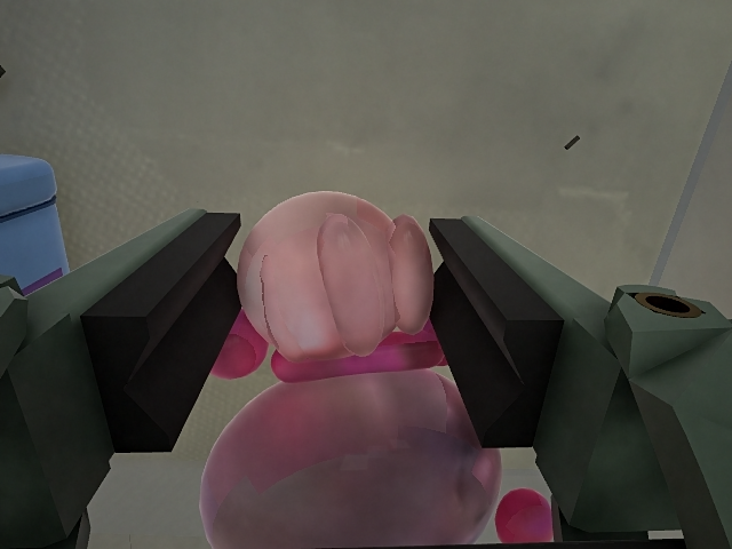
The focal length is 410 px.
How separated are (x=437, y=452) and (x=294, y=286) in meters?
0.05

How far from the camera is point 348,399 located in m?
0.09

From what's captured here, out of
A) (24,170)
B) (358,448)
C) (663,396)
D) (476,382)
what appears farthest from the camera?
(24,170)

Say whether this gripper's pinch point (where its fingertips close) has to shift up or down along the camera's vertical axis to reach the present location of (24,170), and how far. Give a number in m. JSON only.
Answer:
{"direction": "up", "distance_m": 0.023}

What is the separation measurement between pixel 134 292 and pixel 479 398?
0.05m

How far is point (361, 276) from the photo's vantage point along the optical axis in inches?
3.21

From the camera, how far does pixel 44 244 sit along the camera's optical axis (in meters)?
0.12

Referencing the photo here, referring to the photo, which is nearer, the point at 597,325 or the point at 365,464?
the point at 597,325

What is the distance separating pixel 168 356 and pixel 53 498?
23mm

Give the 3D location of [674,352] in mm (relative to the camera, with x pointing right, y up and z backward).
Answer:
(29, -7, -39)

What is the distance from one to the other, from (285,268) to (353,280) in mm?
14

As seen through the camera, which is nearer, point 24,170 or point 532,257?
point 532,257

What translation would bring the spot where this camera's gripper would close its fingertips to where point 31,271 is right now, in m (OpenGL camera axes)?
(-0.086, -0.004, -0.013)

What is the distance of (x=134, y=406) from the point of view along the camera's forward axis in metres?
0.05

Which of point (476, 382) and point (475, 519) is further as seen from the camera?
point (475, 519)

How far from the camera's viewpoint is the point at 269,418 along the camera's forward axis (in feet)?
0.31

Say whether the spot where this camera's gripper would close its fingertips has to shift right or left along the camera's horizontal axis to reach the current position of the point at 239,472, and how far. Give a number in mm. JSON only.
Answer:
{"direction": "left", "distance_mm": 20}

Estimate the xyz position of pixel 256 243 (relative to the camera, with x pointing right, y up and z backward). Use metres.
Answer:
(-0.023, 0.007, -0.087)

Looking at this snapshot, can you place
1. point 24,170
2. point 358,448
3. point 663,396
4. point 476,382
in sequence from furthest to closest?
point 24,170
point 358,448
point 476,382
point 663,396

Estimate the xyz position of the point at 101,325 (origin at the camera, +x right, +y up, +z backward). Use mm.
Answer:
(-31, -6, -49)

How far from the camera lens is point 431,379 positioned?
10.3 centimetres

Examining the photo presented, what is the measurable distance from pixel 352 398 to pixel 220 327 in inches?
1.31

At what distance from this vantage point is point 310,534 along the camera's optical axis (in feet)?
0.28

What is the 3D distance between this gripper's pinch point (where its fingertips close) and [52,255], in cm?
8.9

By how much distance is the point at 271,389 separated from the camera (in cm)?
10.3

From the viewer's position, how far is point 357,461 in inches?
3.37

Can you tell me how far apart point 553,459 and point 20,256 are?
0.13 m
